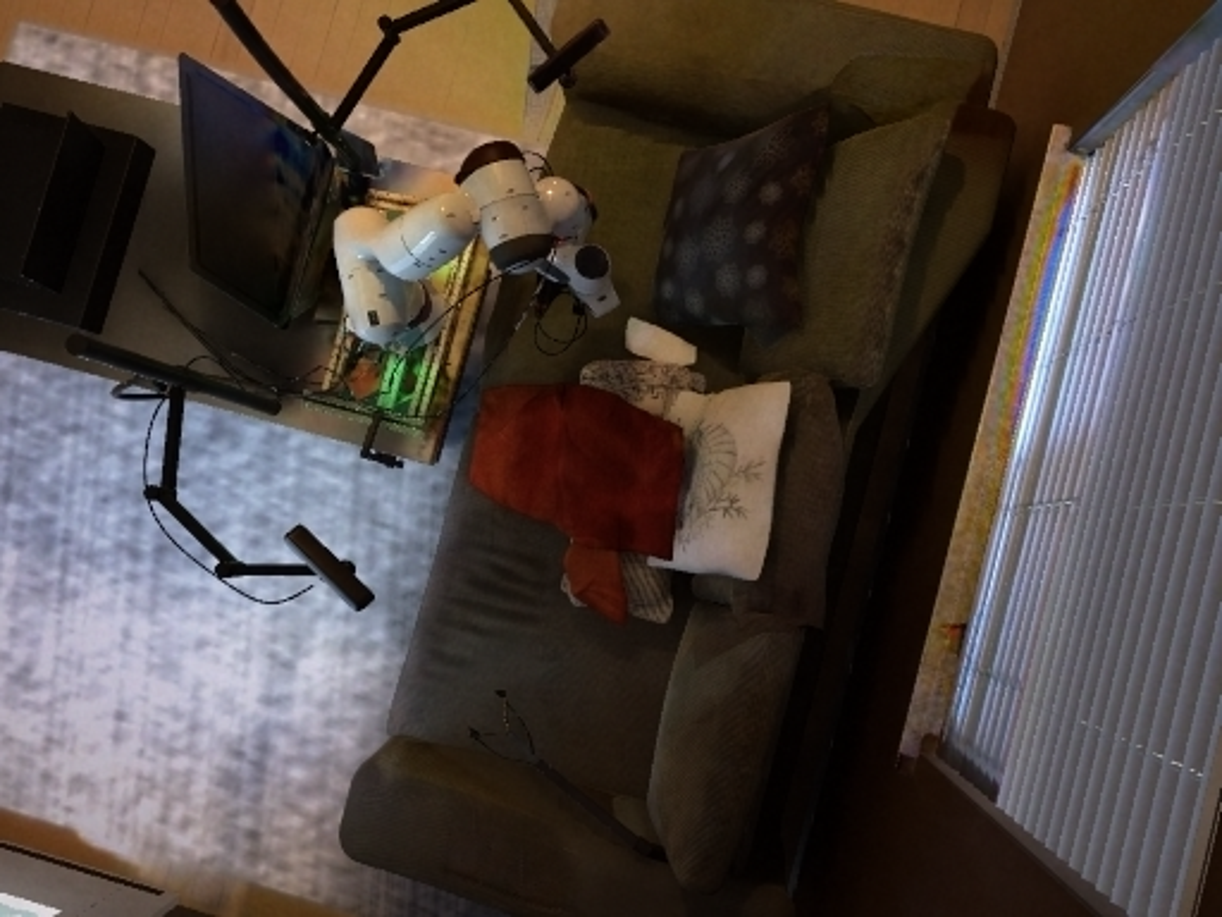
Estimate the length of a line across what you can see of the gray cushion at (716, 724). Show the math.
Real span: about 52.9 cm
Endpoints: (674, 871), (748, 614)
Apparent span = sqrt((748 - 674)^2 + (871 - 614)^2) = 267 px
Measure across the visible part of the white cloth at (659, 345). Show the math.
Real span: about 18.1 cm
Endpoints: (625, 332), (694, 358)
Apparent span = sqrt((694 - 625)^2 + (358 - 332)^2) = 74 px
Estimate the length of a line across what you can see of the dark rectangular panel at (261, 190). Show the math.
Real span: about 47.4 cm
Endpoints: (257, 97), (269, 322)
Apparent span = sqrt((269 - 257)^2 + (322 - 97)^2) = 225 px
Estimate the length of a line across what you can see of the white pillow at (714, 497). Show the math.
Real span: about 40.1 cm
Endpoints: (705, 572), (729, 389)
Apparent span = sqrt((729 - 705)^2 + (572 - 389)^2) = 185 px
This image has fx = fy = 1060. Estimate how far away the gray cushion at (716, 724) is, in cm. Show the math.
Distance from the camera = focal length * real span / apparent span = 1060 * 52.9 / 267 = 210.0 cm
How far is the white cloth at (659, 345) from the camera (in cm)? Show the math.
Distance from the camera = focal length * real span / apparent span = 1060 * 18.1 / 74 = 259.3 cm
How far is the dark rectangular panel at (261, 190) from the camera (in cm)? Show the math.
Distance from the camera = focal length * real span / apparent span = 1060 * 47.4 / 225 = 223.3 cm
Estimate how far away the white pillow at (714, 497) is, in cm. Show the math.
Distance from the camera = focal length * real span / apparent span = 1060 * 40.1 / 185 = 229.8 cm
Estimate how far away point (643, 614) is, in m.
2.478
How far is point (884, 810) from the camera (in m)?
2.191
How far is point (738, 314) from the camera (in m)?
2.380
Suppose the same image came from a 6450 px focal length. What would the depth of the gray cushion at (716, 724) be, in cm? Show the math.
Distance from the camera = focal length * real span / apparent span = 6450 * 52.9 / 267 = 1277.9 cm
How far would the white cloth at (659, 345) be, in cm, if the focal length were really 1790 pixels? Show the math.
Distance from the camera = focal length * real span / apparent span = 1790 * 18.1 / 74 = 437.8 cm
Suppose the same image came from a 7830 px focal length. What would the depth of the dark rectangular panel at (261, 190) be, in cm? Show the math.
Distance from the camera = focal length * real span / apparent span = 7830 * 47.4 / 225 = 1649.5 cm
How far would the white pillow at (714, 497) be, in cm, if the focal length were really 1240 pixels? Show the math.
Distance from the camera = focal length * real span / apparent span = 1240 * 40.1 / 185 = 268.8 cm
